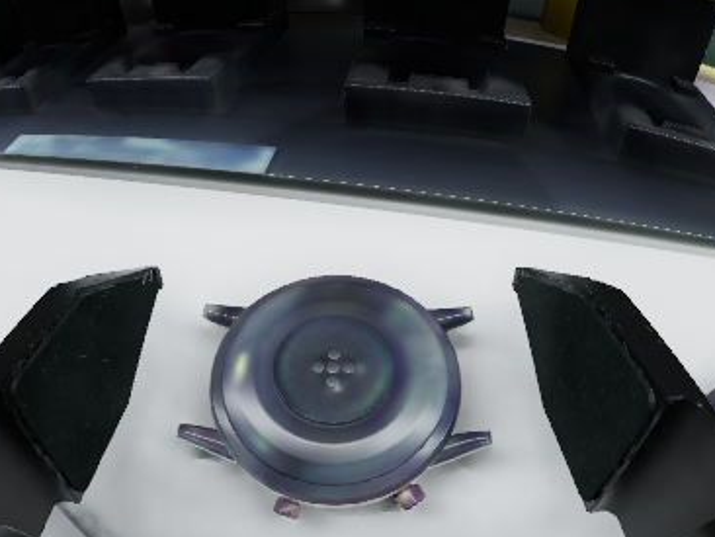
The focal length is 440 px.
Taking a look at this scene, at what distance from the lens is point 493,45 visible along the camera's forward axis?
0.157 meters

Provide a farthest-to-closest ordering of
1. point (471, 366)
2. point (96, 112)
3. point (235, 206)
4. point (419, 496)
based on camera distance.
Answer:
point (96, 112), point (235, 206), point (471, 366), point (419, 496)

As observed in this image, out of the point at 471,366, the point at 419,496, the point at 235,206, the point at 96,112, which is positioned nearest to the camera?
the point at 419,496

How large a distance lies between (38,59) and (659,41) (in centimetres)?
31.2

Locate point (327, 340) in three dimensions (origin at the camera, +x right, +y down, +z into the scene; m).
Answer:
(-0.006, 0.014, 0.083)

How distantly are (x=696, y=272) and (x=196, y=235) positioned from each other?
0.157 m

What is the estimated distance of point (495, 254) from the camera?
0.117 metres

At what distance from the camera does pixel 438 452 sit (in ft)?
0.243

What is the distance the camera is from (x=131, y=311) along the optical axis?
0.080m

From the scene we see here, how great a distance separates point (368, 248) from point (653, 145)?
0.104m

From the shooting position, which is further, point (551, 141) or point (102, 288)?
point (551, 141)

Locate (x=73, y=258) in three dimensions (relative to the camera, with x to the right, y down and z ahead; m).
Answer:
(-0.087, -0.001, 0.114)

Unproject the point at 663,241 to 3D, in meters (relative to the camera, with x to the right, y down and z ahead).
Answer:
(0.097, -0.007, 0.115)

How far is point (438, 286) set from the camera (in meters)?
0.110

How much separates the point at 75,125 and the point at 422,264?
0.147 metres

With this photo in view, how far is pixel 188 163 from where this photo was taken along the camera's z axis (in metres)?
0.127

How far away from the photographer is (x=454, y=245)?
11.9 centimetres

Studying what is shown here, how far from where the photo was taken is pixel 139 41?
198 mm

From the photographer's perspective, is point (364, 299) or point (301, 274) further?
point (301, 274)

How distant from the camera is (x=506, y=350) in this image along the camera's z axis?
0.323ft

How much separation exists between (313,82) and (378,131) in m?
0.042

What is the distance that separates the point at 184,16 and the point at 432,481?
0.209 metres

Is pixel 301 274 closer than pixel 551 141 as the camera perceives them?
Yes
